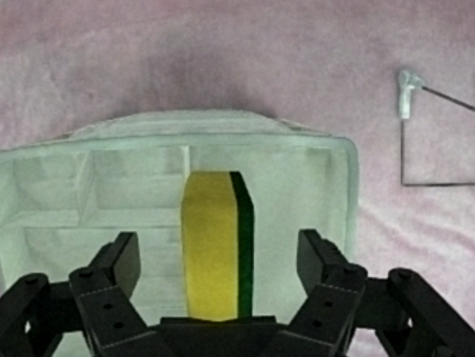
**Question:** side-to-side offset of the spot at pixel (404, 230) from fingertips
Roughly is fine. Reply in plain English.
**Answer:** Maybe 0.26 metres to the right.

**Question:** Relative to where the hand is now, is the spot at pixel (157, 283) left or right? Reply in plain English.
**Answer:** Left, that's it.

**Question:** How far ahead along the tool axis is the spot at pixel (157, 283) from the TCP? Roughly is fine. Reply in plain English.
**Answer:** Approximately 0.04 metres.

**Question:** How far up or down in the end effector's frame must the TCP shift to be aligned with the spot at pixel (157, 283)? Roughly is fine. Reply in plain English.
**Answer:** You'd move 0.04 metres down.

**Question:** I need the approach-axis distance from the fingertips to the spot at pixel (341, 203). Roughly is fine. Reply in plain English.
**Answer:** The spot at pixel (341, 203) is 0.03 metres ahead.

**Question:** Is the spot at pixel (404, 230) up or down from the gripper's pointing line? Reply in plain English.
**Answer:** Move the gripper down.

